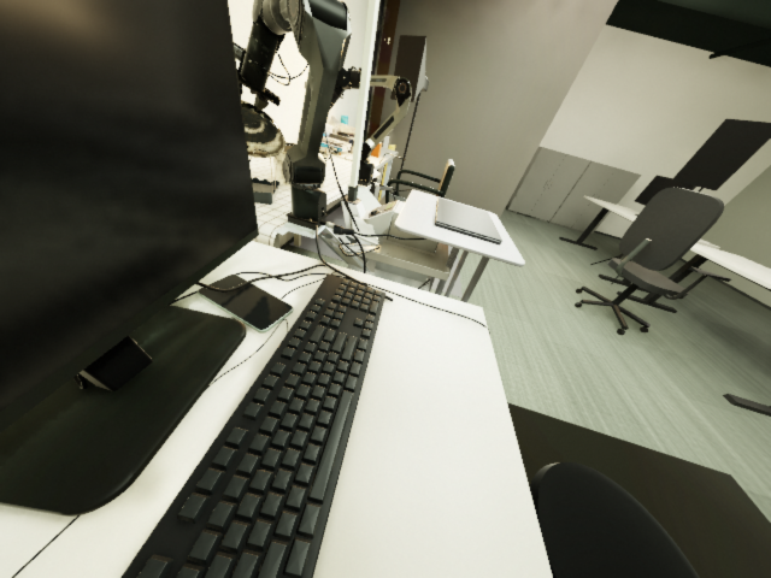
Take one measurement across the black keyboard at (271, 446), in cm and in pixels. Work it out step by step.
Real span: about 14.1 cm
Edge pixels: (229, 418), (334, 490)
Span in pixels = sqrt((334 - 229)^2 + (490 - 418)^2) = 127 px
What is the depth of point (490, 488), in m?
0.275
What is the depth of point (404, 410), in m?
0.325
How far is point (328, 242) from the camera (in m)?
0.844
